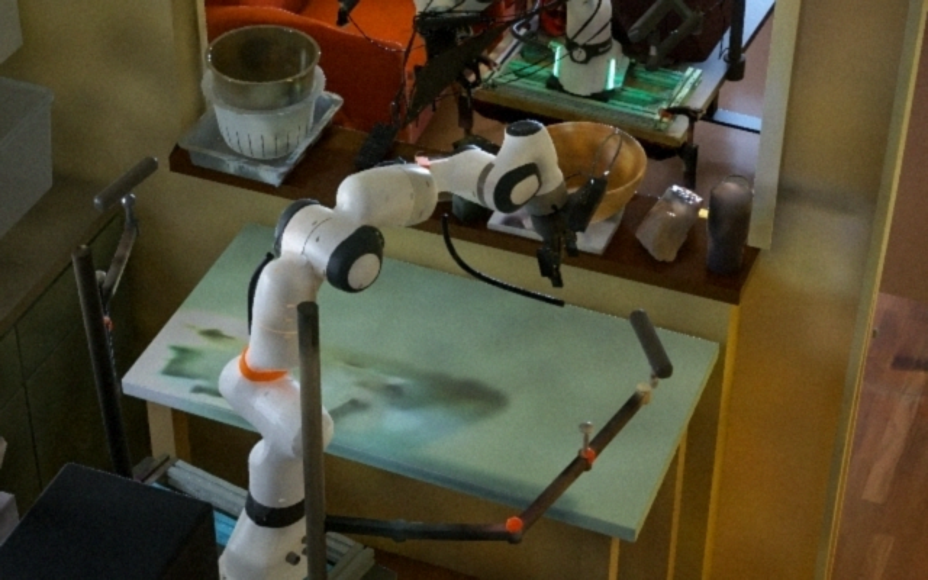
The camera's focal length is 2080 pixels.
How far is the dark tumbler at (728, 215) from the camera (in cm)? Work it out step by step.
True span ≈ 18.8 cm
Edges: (723, 273), (732, 182)
Span in pixels = √((732 − 723)² + (273 − 182)²) = 91 px
Depth = focal length × true span ÷ span in pixels = 2080 × 18.8 ÷ 91 = 429.7 cm
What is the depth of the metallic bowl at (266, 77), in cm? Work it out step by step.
True span ≈ 22.4 cm
Edges: (207, 67), (314, 67)
Span in pixels = 314 − 207 = 107 px
Depth = focal length × true span ÷ span in pixels = 2080 × 22.4 ÷ 107 = 435.4 cm
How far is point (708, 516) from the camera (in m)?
4.61
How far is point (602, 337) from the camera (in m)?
4.29
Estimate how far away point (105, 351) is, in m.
3.56
